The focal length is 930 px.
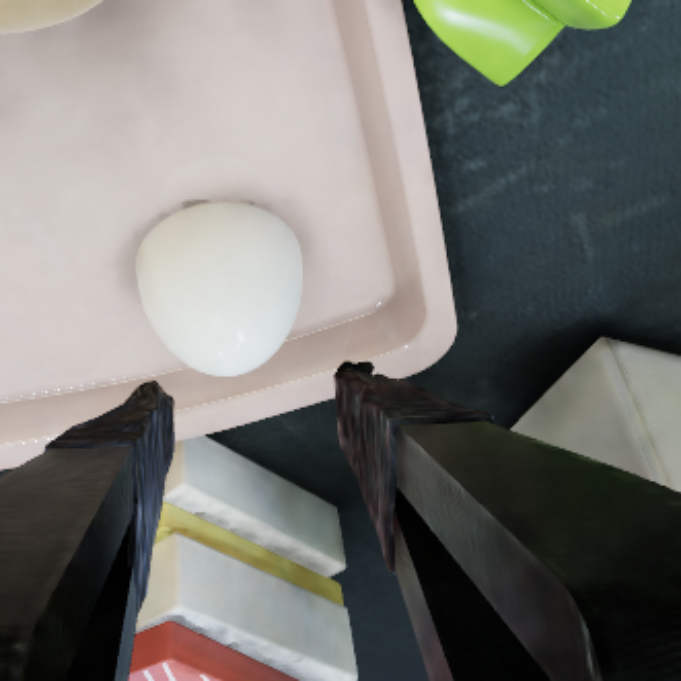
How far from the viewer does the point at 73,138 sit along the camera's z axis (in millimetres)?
185

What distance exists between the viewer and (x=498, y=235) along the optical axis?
23.0 centimetres

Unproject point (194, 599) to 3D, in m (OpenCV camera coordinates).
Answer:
(-0.038, 0.064, 0.243)

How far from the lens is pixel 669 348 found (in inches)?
10.80

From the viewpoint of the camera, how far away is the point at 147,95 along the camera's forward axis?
0.591ft

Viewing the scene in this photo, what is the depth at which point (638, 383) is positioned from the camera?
0.247 metres

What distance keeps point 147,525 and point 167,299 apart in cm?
7.9

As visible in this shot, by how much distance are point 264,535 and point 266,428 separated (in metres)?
0.031

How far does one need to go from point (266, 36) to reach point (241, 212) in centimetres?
4.3

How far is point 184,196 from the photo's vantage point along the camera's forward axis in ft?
0.663

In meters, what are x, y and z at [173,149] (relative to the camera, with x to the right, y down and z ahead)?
(-0.036, -0.041, 0.192)

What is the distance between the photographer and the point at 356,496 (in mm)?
314

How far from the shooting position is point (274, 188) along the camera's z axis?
0.204 m

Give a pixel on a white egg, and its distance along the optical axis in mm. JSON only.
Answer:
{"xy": [210, 262], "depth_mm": 195}
